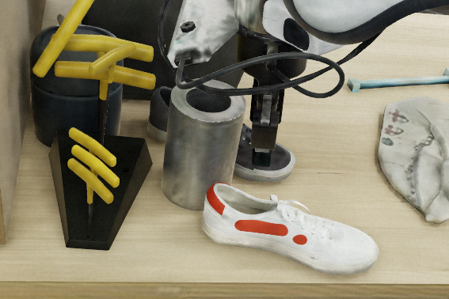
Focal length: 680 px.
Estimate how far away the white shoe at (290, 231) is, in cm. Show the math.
True span ≈ 23.9 cm
Edge pixels: (204, 207), (377, 256)
Span in the image = sqrt((377 - 204)^2 + (256 - 207)^2) = 180 px
Depth = focal length * true span / span in the image = 680 * 23.9 / 180 = 90.3 cm
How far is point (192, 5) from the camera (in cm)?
69.6
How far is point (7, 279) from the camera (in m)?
0.831
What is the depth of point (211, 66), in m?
1.107
